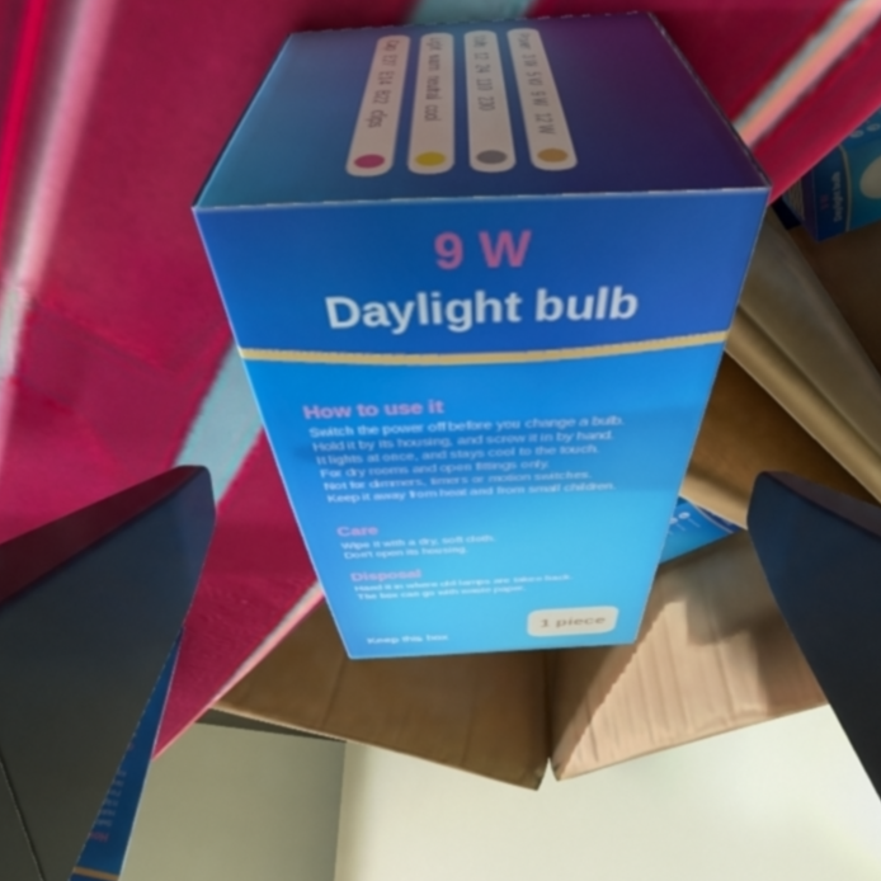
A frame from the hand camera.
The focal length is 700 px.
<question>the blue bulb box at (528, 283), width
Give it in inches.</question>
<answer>Best guess: 2.6 in.</answer>
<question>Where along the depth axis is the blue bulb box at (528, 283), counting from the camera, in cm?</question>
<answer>I'd estimate 8.9 cm.</answer>
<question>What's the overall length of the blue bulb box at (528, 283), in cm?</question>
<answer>12.6 cm or so.</answer>
